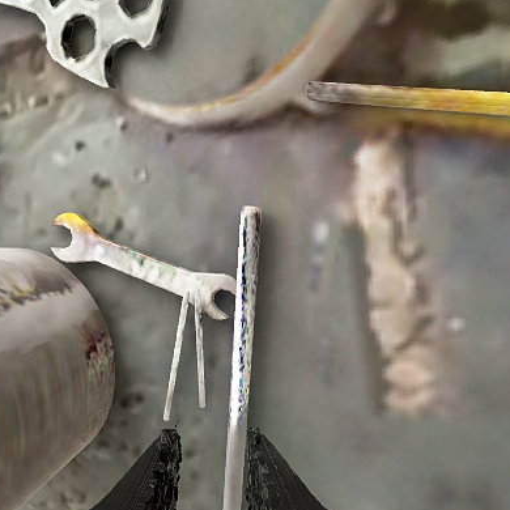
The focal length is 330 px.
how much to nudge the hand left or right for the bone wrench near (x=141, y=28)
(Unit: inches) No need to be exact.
The side-to-side move that centers the gripper on the bone wrench near (x=141, y=28) is 1 inch left.
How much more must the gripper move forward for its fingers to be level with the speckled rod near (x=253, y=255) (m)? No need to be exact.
The forward offset of the speckled rod near (x=253, y=255) from the gripper's fingertips along the gripper's pointing direction is 0.04 metres.
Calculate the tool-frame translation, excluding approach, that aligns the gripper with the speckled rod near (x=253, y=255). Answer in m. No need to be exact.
In the tool frame, pointing the fingers straight at the speckled rod near (x=253, y=255) calls for a shift of 0.01 metres right and 0.05 metres up.
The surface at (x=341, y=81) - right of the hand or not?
Yep
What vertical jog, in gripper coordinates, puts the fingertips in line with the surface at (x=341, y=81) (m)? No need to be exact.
The gripper's vertical error to the surface at (x=341, y=81), expressed in its own frame, is 0.10 metres up.
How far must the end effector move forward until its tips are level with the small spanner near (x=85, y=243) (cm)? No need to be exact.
Ignoring sideways offset, the small spanner near (x=85, y=243) is ahead of the fingertips along the gripper's axis by 7 centimetres.
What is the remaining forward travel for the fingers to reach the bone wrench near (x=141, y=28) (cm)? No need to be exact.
Only counting the approach direction, the bone wrench near (x=141, y=28) is forward of the fingertip plane by 7 centimetres.
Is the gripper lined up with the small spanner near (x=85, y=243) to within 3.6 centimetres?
Nope
